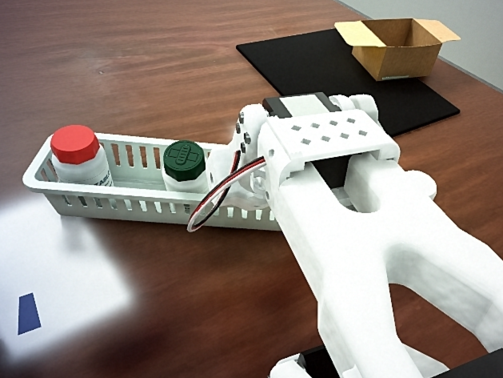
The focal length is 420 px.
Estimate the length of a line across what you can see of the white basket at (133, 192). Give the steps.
Actual size ~ 8.6 cm
Opposite edges: (112, 219), (118, 134)
Size in pixels = sqrt((118 - 112)**2 + (219 - 134)**2) = 85 px
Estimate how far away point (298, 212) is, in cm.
14.1
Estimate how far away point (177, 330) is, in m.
0.348
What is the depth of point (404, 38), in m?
0.746
